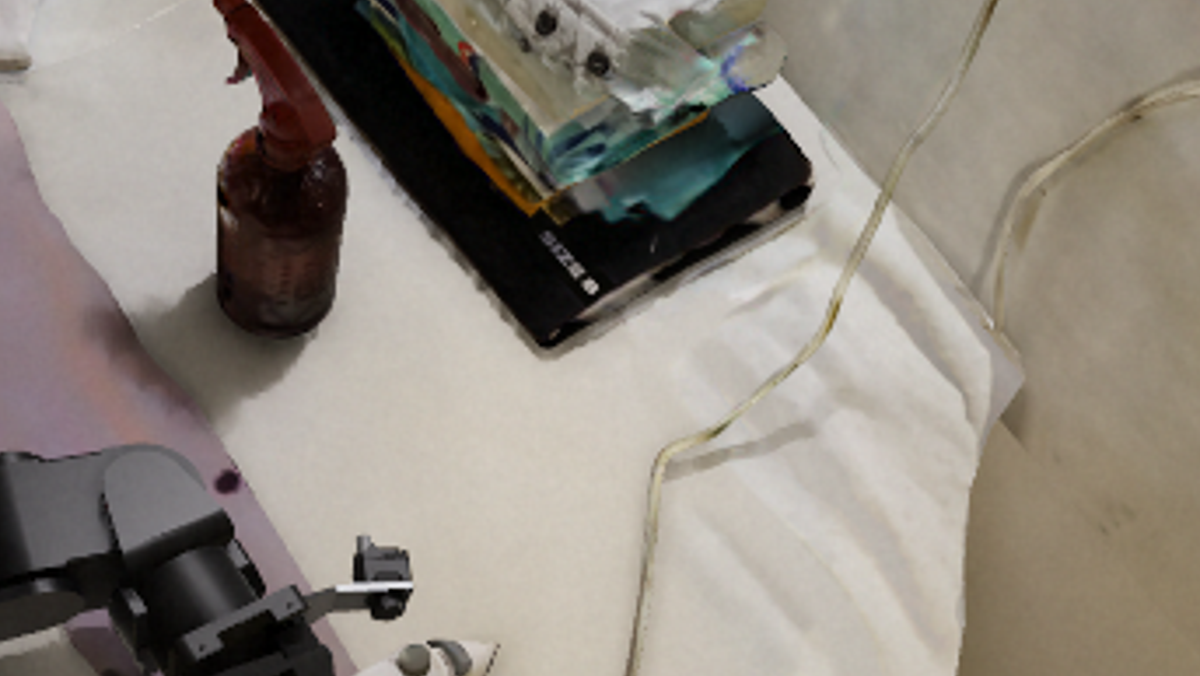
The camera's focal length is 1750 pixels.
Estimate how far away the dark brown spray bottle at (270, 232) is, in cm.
96.6
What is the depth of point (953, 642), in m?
1.05
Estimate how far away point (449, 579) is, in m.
1.00
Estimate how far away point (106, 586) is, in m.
0.84
